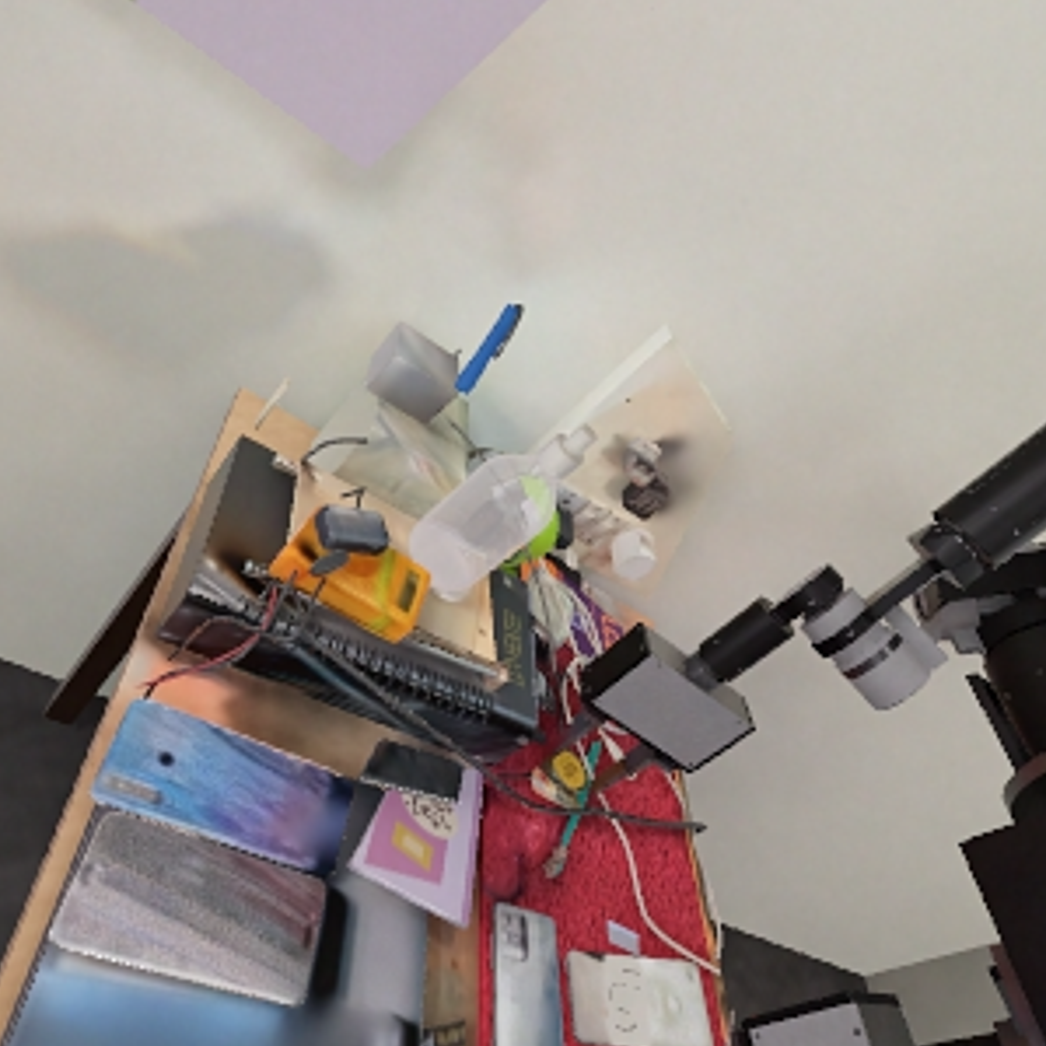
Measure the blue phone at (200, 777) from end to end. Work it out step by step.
True span ≈ 18.5 cm
Edge pixels: (108, 747), (346, 826)
Span in pixels = √((346 - 108)² + (826 - 747)²) = 251 px
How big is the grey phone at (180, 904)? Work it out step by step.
True span ≈ 16.7 cm
Edge pixels: (73, 876), (317, 940)
Span in pixels = √((317 - 73)² + (940 - 876)²) = 252 px
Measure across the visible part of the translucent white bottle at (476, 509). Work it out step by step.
True span ≈ 7.6 cm
Edge pixels: (456, 486), (512, 552)
Span in pixels = √((512 - 456)² + (552 - 486)²) = 87 px
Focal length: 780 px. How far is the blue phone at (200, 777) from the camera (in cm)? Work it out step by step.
Distance from the camera = focal length · true span / span in pixels = 780 · 18.5 / 251 = 57.5 cm
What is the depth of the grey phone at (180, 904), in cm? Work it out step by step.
Distance from the camera = focal length · true span / span in pixels = 780 · 16.7 / 252 = 51.7 cm
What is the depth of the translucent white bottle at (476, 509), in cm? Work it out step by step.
Distance from the camera = focal length · true span / span in pixels = 780 · 7.6 / 87 = 68.1 cm
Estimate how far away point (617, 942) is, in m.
0.728
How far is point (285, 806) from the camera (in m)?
0.577
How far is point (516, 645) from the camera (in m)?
0.779
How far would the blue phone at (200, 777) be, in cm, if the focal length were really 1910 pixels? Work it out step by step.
Distance from the camera = focal length · true span / span in pixels = 1910 · 18.5 / 251 = 140.8 cm
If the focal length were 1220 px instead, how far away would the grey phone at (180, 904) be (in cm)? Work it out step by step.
Distance from the camera = focal length · true span / span in pixels = 1220 · 16.7 / 252 = 80.8 cm
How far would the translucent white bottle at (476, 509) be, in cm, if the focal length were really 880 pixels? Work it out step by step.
Distance from the camera = focal length · true span / span in pixels = 880 · 7.6 / 87 = 76.9 cm
